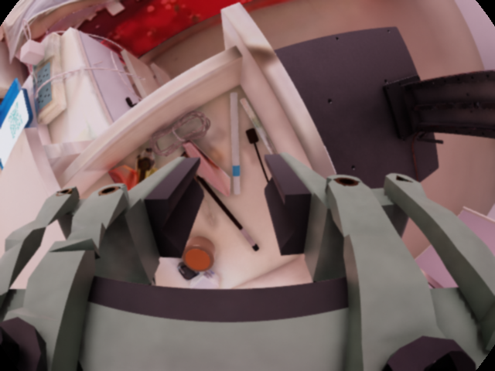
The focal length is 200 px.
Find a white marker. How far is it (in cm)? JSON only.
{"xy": [234, 129], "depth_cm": 23.0}
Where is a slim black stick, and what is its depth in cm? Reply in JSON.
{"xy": [209, 191], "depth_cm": 24.8}
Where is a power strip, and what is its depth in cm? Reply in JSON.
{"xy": [52, 67], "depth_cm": 17.3}
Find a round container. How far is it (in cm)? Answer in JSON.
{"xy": [202, 243], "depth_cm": 24.8}
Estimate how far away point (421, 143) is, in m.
0.491
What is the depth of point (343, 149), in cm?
48.3
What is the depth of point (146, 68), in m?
0.494
